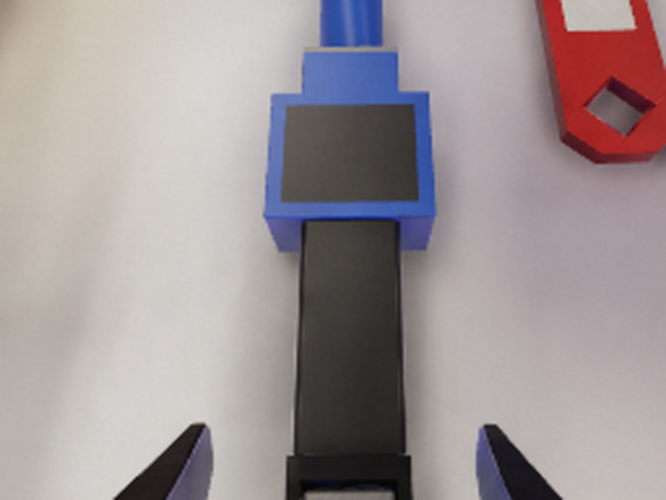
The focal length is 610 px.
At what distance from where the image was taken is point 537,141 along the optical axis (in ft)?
0.59

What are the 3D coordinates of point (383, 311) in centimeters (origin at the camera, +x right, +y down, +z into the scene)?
(1.2, 1.3, 14.1)

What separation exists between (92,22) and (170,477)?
0.544 feet

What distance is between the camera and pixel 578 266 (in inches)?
6.58

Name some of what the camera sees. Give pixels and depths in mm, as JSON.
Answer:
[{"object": "red tag", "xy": [617, 50], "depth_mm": 180}]

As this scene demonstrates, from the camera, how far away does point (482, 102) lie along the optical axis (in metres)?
0.18

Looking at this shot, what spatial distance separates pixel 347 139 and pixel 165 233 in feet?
0.20

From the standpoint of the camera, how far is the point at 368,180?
150mm

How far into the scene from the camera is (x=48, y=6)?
206 millimetres

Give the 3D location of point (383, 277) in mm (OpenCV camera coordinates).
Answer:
(12, 5, 144)

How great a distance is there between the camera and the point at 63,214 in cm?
18.1

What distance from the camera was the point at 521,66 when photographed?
189mm

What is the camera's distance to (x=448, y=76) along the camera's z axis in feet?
0.62
